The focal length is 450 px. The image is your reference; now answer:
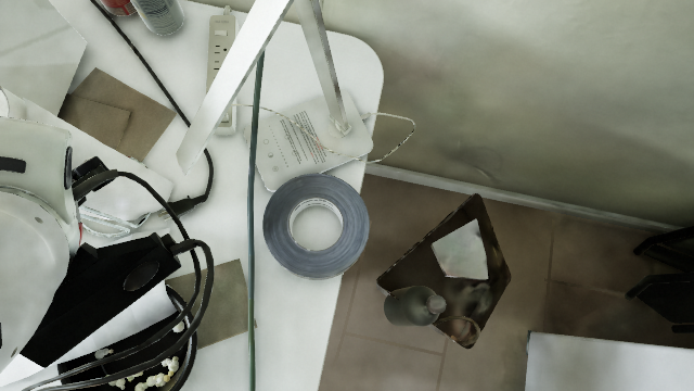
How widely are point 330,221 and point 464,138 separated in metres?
0.561

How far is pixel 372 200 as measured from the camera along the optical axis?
4.859 ft

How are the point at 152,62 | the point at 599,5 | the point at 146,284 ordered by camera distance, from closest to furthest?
the point at 146,284 → the point at 599,5 → the point at 152,62

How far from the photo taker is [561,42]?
0.705 m

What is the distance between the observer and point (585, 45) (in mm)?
699

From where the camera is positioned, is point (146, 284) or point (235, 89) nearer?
point (146, 284)

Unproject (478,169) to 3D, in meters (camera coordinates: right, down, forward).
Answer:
(0.387, -0.075, 1.307)

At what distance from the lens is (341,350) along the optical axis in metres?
1.362

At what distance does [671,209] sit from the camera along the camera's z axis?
129.8 cm

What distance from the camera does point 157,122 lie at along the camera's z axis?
72.2 centimetres

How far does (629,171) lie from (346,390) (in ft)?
3.219

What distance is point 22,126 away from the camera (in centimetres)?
30.5

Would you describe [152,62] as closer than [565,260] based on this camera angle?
Yes

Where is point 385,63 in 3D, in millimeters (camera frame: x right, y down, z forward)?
(75, -255, 864)

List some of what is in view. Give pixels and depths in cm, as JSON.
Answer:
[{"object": "brown rectangular sheet", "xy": [145, 124], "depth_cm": 72.1}, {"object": "dark grey tape roll", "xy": [315, 184], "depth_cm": 65.9}, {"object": "dark green cord", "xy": [251, 239], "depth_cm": 62.9}, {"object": "white desk lamp", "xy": [328, 117], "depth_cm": 72.6}]

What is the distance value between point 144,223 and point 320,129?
1.011 ft

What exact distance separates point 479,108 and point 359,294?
715 millimetres

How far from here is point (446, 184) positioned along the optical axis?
1.441m
